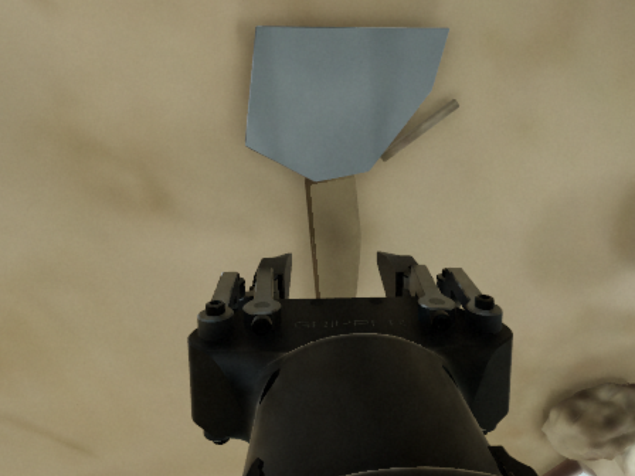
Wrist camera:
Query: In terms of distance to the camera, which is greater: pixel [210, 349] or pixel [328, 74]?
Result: pixel [328, 74]
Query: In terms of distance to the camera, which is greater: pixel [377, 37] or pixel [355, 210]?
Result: pixel [355, 210]
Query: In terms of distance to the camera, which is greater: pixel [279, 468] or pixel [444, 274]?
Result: pixel [444, 274]
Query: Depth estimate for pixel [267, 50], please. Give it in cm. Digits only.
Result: 18.6
